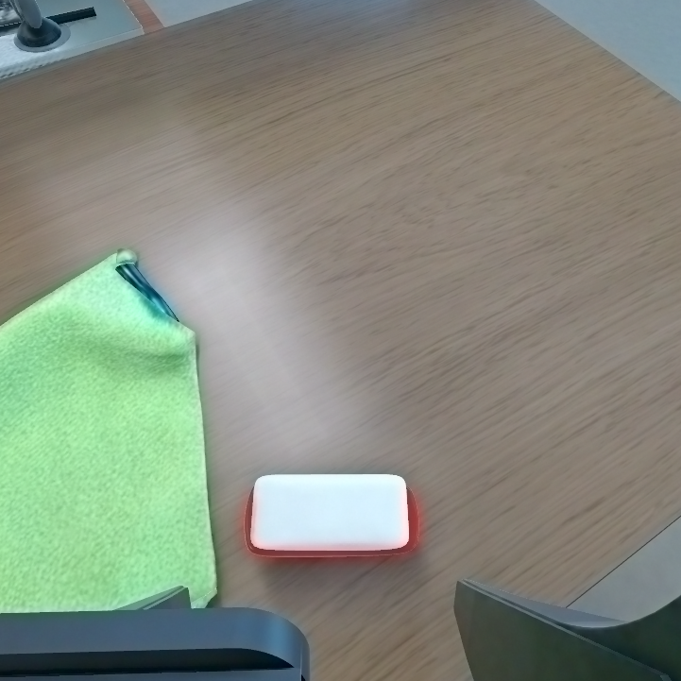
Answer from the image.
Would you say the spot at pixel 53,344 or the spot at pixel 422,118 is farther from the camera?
The spot at pixel 422,118 is more distant.

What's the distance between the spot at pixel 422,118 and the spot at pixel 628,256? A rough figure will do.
That's roughly 15 cm.

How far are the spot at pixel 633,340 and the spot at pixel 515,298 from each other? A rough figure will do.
Close to 6 cm.

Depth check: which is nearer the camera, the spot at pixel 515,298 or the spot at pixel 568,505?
Looks like the spot at pixel 568,505.

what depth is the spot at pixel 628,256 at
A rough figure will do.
Roughly 29 cm from the viewpoint.

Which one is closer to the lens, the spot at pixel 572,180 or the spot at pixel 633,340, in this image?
The spot at pixel 633,340 is nearer the lens.

